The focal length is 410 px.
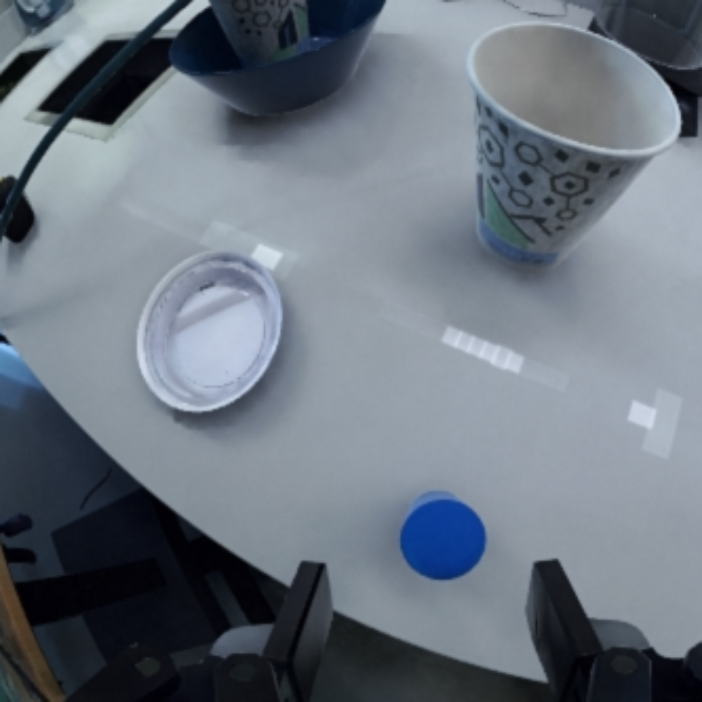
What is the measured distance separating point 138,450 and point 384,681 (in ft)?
3.62

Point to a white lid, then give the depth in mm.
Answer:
[207,346], 229 mm

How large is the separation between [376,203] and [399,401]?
0.400ft

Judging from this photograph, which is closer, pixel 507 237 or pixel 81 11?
pixel 507 237

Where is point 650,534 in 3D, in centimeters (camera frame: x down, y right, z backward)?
(10.3, 15.0, -15.8)

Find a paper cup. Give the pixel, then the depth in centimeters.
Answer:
(601,127), 15.2 centimeters

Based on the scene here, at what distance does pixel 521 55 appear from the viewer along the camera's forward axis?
138 mm

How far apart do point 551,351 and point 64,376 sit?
31.7 centimetres

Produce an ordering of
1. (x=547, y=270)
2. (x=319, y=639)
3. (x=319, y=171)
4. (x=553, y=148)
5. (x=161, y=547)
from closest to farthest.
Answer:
(x=319, y=639) → (x=553, y=148) → (x=547, y=270) → (x=319, y=171) → (x=161, y=547)

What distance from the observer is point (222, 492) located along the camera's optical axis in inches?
8.11

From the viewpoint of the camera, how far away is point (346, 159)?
0.25 m

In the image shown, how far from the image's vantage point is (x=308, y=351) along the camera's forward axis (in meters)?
0.22

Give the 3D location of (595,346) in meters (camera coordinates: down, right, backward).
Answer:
(0.000, 0.131, -0.192)

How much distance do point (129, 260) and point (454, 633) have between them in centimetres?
30.5

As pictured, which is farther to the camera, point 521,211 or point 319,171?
point 319,171

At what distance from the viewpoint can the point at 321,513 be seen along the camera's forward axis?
7.66 inches

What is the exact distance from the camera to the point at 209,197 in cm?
26.5

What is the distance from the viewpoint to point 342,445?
20.2 cm

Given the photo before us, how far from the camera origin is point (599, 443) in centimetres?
17.8
